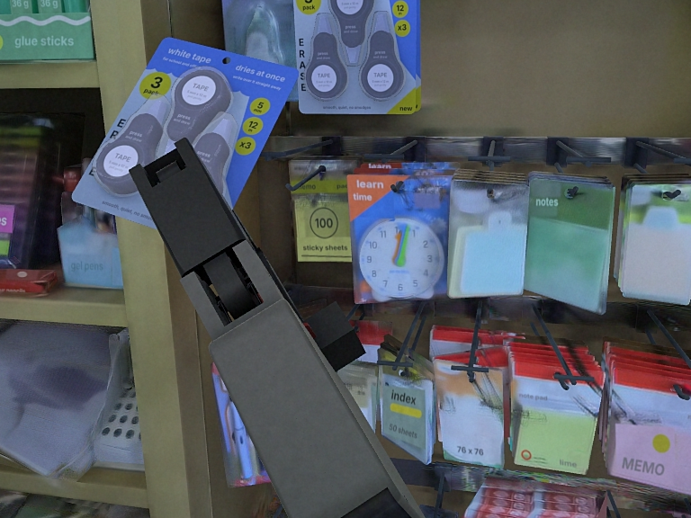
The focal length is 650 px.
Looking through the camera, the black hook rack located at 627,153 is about 74 centimeters away.
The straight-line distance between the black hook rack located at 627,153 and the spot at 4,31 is 66 centimeters.
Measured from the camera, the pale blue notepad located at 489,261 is 64 centimeters away.
